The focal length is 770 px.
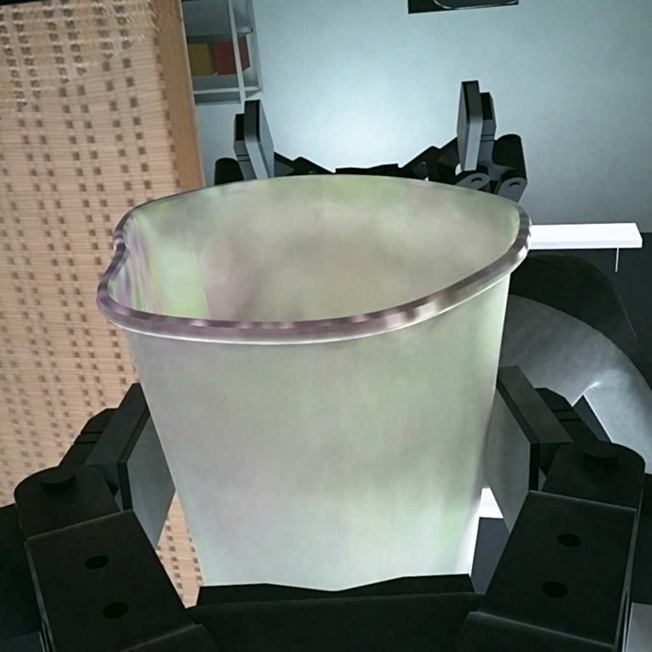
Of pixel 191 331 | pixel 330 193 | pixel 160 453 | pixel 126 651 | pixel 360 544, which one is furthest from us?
pixel 330 193

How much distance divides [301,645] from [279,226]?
0.332ft

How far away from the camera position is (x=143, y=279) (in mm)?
140

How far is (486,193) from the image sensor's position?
0.140 meters

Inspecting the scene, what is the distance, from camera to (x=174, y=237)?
0.153 m

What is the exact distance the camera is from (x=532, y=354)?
49.5 centimetres

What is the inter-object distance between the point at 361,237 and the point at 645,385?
17.20 inches

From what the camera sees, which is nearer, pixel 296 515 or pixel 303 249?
pixel 296 515

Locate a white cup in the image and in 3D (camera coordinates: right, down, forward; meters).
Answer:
[316, 309], at (-0.002, -0.004, 0.169)

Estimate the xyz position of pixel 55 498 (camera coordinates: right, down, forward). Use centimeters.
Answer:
(-3.7, 2.4, 10.5)

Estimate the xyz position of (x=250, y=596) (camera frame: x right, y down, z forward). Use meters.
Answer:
(-0.008, 0.030, 0.086)

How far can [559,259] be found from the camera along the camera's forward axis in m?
0.523

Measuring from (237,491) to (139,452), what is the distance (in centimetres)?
2.1

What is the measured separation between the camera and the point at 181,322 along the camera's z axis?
96mm

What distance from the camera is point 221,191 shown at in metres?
0.157

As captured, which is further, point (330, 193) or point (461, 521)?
point (330, 193)

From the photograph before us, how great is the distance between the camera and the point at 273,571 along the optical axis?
0.401 feet
